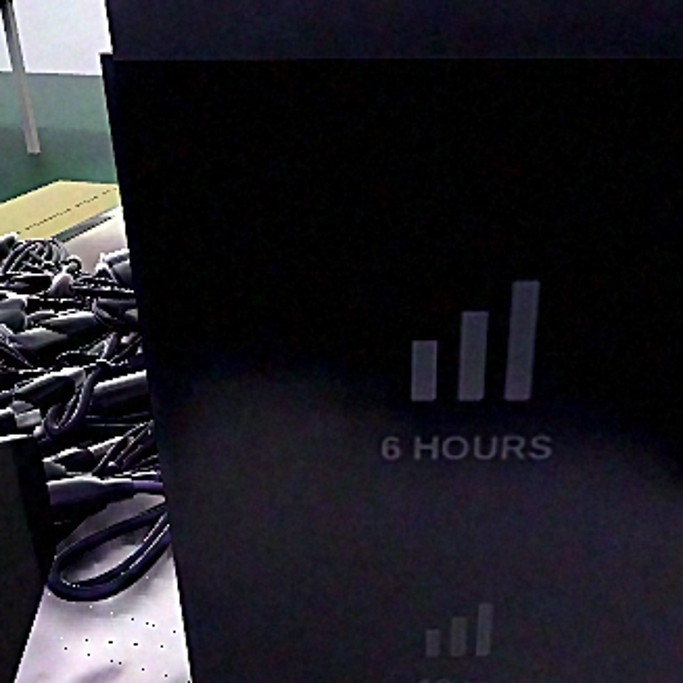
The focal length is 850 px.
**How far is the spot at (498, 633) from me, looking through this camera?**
88 millimeters.

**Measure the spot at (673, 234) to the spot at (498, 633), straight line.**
45 millimeters.

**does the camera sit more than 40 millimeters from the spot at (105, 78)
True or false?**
True.

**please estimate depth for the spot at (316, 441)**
79 millimeters.

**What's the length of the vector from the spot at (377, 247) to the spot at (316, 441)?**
20 millimeters.

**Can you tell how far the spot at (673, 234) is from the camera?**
69 millimeters.

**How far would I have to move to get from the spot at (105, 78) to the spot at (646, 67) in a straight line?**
41 millimeters.

